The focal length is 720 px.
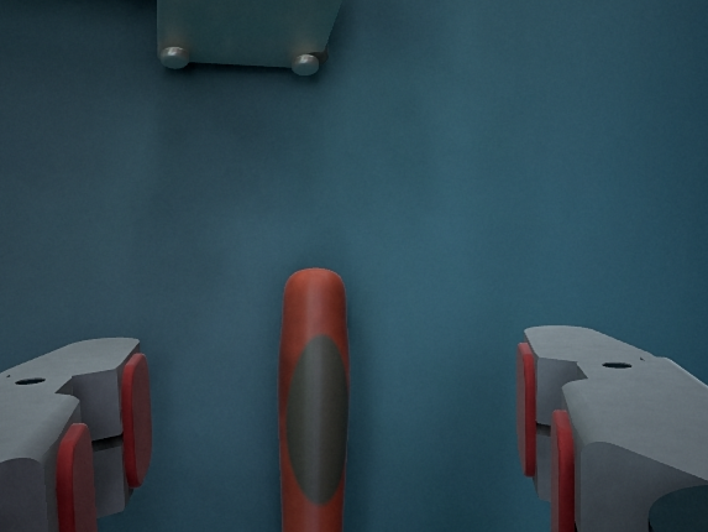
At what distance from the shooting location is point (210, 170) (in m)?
0.27

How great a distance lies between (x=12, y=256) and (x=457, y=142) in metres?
0.18

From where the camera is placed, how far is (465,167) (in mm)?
301

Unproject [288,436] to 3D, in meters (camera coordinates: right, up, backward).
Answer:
(-0.021, -0.055, -0.231)

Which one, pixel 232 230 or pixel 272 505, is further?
pixel 232 230

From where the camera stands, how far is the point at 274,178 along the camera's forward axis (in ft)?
0.91

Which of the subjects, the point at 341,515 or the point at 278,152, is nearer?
the point at 341,515

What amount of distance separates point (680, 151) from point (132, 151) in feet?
0.80

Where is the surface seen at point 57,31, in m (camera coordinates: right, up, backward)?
(-0.112, 0.089, -0.273)

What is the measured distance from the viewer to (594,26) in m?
0.34

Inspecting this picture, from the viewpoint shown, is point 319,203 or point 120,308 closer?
point 120,308

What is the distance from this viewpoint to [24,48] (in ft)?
0.88

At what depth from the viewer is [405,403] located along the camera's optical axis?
26.5 centimetres

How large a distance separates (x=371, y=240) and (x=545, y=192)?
8.3 cm

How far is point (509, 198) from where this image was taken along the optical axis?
0.993 feet

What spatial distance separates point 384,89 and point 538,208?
0.08m

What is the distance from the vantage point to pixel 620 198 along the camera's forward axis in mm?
317
